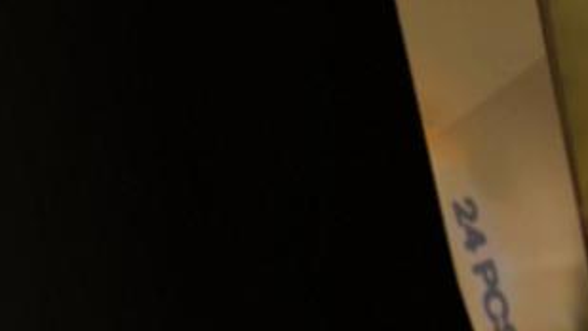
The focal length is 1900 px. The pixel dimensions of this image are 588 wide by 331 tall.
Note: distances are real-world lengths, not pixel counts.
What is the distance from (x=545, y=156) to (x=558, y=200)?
0.023 meters

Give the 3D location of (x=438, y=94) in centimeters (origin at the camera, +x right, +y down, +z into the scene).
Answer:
(6.4, -3.1, 83.5)

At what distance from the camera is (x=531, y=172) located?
2.710ft

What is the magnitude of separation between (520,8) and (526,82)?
4.4cm

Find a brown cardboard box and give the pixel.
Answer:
(512, 185)

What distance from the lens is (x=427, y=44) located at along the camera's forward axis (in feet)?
2.789

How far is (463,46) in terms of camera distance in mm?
857

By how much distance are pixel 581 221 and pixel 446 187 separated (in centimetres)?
6.5

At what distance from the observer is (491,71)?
2.799ft

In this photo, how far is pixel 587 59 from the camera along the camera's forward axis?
88.3 cm

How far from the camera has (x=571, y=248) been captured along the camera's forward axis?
0.809m

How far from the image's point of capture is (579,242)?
2.664ft

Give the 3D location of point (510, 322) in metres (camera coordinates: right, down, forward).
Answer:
(0.089, 0.064, 0.774)

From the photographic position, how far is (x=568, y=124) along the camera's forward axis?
0.854 meters
